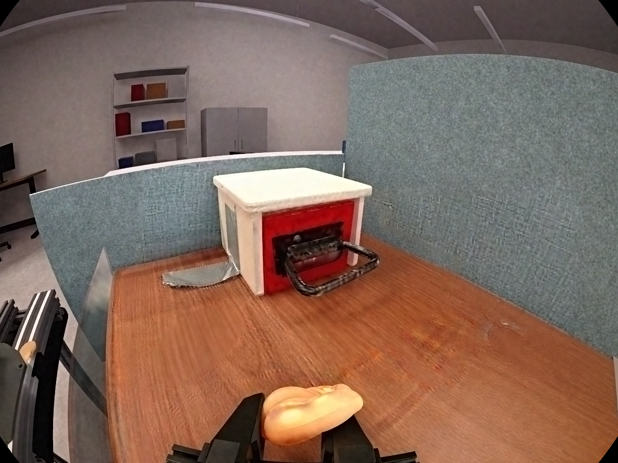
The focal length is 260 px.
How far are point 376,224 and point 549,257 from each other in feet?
0.923

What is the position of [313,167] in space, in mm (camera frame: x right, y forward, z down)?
(8, 429, -110)

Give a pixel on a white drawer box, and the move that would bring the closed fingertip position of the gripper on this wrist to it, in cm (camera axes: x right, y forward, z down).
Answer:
(238, 205), offset (-5.9, 12.2, -11.6)

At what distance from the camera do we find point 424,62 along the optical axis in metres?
0.277

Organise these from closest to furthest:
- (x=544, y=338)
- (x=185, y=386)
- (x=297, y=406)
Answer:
(x=297, y=406)
(x=185, y=386)
(x=544, y=338)

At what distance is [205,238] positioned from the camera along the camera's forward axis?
0.366m

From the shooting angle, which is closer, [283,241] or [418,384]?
[418,384]

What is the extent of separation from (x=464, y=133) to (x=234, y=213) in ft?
0.961

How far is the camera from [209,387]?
151mm

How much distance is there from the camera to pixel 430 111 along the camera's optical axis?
29.4 centimetres

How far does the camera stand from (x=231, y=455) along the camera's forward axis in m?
0.064

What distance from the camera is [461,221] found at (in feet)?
0.962

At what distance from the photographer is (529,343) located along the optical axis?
0.569 feet

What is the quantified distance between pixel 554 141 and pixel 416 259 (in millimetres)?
247

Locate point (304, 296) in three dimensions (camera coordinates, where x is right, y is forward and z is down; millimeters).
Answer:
(-4, 263, 69)

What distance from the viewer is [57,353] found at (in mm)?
169

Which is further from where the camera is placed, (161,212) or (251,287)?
(161,212)

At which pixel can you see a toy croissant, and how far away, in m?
(289,421), 0.078 m

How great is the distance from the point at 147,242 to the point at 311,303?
0.811 feet
